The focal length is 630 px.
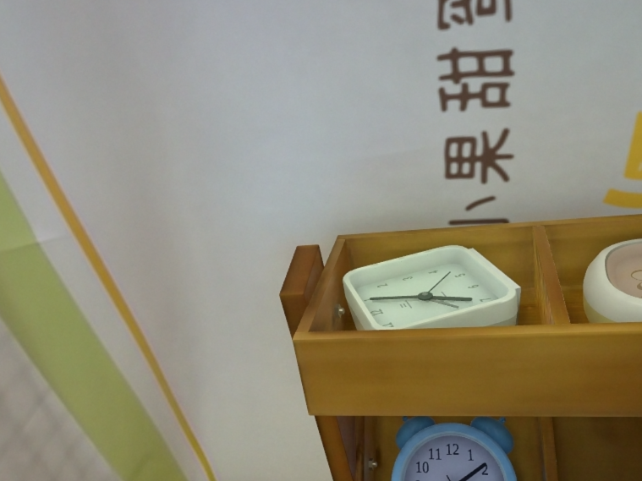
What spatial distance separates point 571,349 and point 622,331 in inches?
0.93

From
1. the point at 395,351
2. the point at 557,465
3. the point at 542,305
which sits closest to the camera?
the point at 395,351

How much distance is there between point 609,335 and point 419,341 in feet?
0.29

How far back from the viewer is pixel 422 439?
0.45m

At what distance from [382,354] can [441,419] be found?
19.6 centimetres

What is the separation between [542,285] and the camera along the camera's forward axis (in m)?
0.36

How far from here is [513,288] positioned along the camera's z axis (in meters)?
0.35

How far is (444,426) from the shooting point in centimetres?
44.9

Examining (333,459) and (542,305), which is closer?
(542,305)

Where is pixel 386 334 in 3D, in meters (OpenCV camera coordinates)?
(0.033, 0.047, 0.319)

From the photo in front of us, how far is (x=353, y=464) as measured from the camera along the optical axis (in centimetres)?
44.4

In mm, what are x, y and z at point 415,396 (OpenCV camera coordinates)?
(49, 81, 328)

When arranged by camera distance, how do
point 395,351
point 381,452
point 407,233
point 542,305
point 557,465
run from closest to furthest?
point 395,351 → point 542,305 → point 407,233 → point 557,465 → point 381,452

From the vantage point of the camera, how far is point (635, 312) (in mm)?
328

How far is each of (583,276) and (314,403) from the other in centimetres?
20.0

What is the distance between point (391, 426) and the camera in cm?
49.7

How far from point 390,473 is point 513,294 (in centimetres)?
20.9

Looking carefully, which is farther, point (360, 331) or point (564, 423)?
point (564, 423)

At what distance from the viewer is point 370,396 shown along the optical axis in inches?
13.16

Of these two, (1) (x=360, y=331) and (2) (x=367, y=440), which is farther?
(2) (x=367, y=440)

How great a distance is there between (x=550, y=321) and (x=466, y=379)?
0.05 meters

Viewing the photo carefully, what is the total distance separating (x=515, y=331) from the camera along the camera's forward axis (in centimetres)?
30.2

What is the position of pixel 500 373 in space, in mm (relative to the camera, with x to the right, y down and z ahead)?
(89, 66, 312)
